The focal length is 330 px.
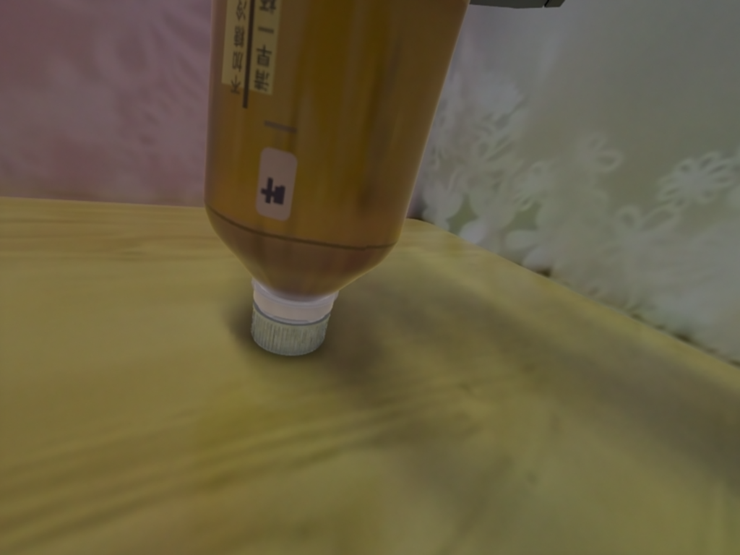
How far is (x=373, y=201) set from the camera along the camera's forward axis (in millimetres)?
88

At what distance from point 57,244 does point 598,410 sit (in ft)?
0.820

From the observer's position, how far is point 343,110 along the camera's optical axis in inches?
2.93

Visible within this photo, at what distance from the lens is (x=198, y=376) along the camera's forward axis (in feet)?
0.342

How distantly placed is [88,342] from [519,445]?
0.469 feet

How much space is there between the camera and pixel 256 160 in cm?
7.9

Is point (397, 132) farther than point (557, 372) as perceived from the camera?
No

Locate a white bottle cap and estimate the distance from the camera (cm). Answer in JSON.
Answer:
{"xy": [291, 337], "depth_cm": 11.9}

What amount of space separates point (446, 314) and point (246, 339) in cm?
10.7

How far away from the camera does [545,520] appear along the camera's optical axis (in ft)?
0.289

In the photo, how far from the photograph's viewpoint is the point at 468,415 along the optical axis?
117 mm

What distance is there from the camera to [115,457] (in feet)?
0.253

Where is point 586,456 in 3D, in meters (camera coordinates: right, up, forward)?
(0.073, -0.060, 0.113)

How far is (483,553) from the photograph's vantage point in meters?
0.077

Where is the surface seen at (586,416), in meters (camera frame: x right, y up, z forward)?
(0.086, -0.055, 0.132)

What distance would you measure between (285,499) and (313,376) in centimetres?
4.3

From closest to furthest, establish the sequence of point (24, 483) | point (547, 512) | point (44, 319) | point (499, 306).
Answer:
point (24, 483) → point (547, 512) → point (44, 319) → point (499, 306)
